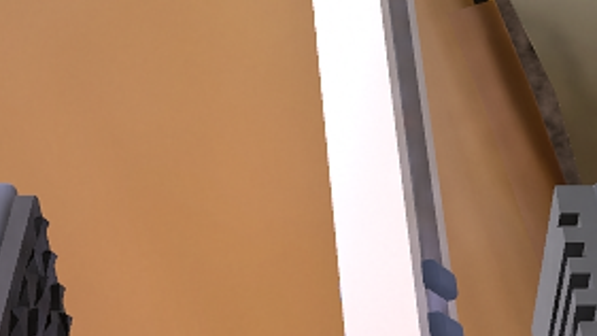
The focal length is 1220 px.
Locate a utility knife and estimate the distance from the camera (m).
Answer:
(411,277), 0.155 m

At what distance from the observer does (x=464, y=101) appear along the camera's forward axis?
0.19 m

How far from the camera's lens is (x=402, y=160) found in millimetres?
163

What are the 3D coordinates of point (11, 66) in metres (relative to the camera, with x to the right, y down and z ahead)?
(-0.045, -0.016, 0.191)

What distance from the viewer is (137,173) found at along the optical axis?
0.605 ft

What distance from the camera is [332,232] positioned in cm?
18.0

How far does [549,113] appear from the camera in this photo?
189 mm

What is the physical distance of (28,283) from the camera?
12.7cm

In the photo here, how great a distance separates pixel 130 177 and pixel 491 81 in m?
0.06

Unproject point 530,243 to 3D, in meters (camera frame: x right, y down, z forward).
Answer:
(0.034, 0.011, 0.178)

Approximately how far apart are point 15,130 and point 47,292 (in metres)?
0.06

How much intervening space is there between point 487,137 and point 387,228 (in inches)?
1.31

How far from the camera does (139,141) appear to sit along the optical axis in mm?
186

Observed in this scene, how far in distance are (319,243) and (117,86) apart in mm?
40

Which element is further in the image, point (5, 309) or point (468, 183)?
point (468, 183)

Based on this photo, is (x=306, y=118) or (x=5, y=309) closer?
(x=5, y=309)

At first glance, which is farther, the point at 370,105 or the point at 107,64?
the point at 107,64

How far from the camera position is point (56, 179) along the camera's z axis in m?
0.18
